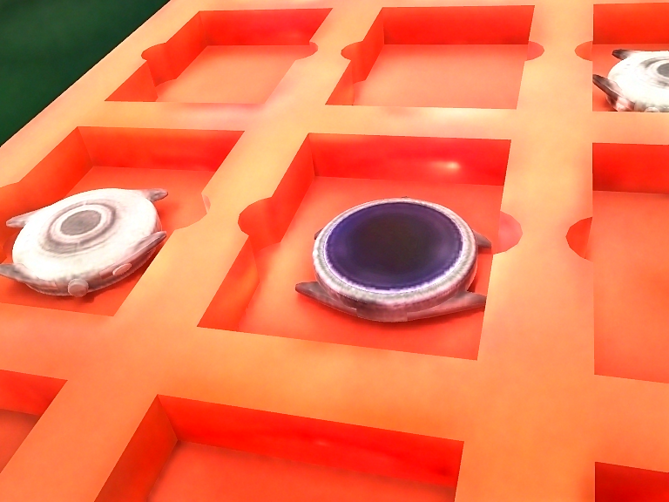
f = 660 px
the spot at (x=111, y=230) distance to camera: 19 cm.
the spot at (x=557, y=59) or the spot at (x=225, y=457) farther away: The spot at (x=557, y=59).
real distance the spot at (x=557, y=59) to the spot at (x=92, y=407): 18 cm.
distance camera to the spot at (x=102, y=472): 12 cm.
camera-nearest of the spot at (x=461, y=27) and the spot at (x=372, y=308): The spot at (x=372, y=308).
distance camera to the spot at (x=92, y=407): 13 cm.
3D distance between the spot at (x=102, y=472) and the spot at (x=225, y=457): 3 cm.
